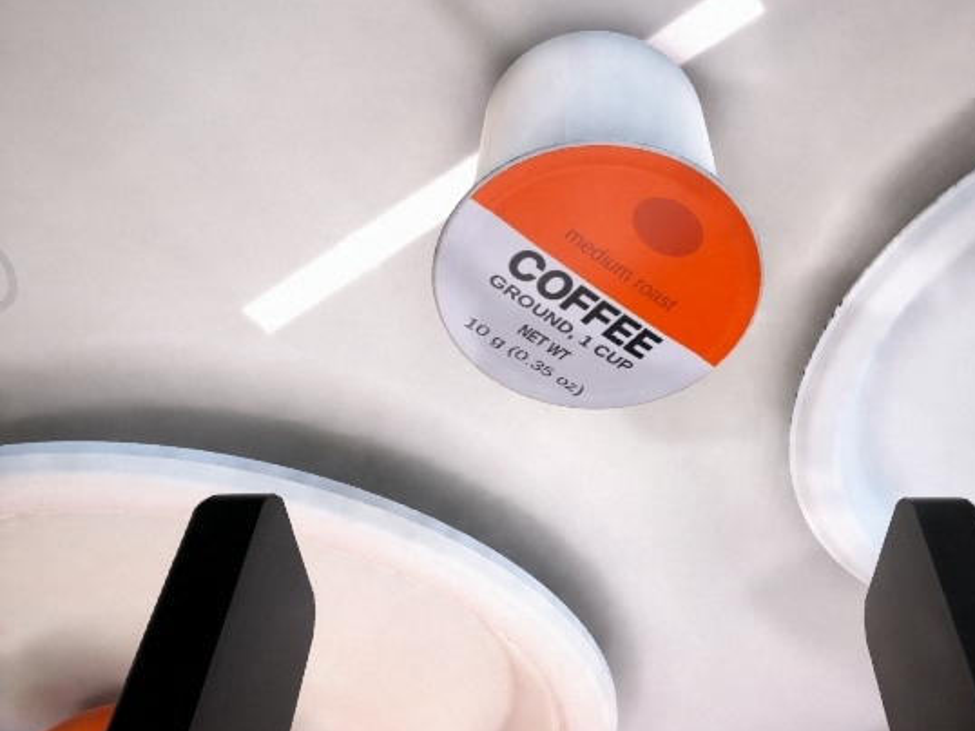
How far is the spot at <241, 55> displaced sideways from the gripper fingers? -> left: 5.6 cm
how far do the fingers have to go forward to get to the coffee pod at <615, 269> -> 4.0 cm
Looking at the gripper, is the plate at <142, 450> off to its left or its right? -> left
